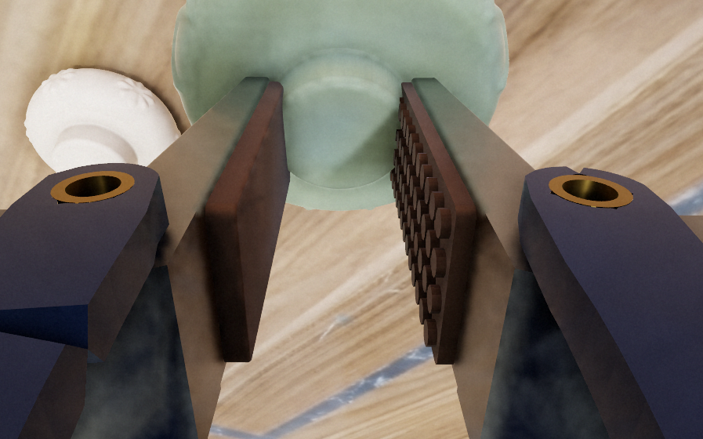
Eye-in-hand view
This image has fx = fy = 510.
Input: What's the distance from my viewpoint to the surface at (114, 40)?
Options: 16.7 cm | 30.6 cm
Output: 16.7 cm
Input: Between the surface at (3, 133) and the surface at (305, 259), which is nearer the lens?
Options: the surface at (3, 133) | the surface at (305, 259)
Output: the surface at (3, 133)
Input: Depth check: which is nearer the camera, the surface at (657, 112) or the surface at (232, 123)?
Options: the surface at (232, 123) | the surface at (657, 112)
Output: the surface at (232, 123)
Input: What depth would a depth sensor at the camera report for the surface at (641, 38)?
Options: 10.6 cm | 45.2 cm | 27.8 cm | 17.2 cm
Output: 17.2 cm
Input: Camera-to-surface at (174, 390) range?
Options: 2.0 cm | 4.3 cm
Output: 4.3 cm
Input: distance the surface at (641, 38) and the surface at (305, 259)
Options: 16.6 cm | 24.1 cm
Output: 16.6 cm
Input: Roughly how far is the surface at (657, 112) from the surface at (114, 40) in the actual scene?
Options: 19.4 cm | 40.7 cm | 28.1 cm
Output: 19.4 cm
